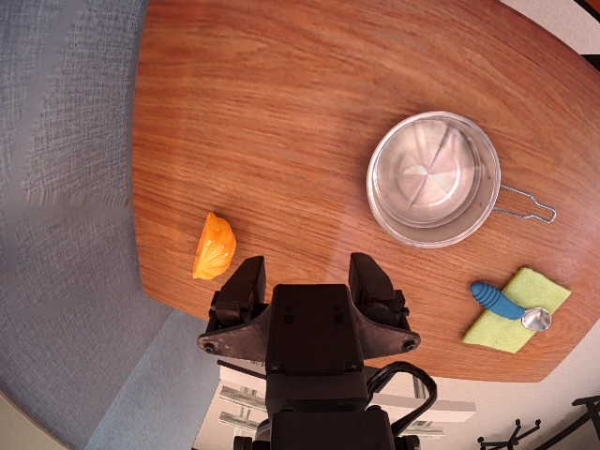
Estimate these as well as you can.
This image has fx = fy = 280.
With 2.5 inches more along my pointing direction, would I still be short of the silver metal vessel?
(A) No (B) Yes
Answer: A
To center the point at column 280, row 169 on the gripper's axis, what sideways and vertical motion is required?
(A) left: 0.8 inches; up: 1.6 inches (B) left: 0.8 inches; down: 1.6 inches
Answer: A
From the wrist cam's point of view, where is the silver metal vessel relative to the gripper's aim, horizontally and vertically?
(A) right: 4.3 inches; up: 2.3 inches (B) right: 4.3 inches; down: 2.3 inches (C) left: 4.3 inches; down: 2.3 inches (D) left: 4.3 inches; up: 2.3 inches
Answer: A
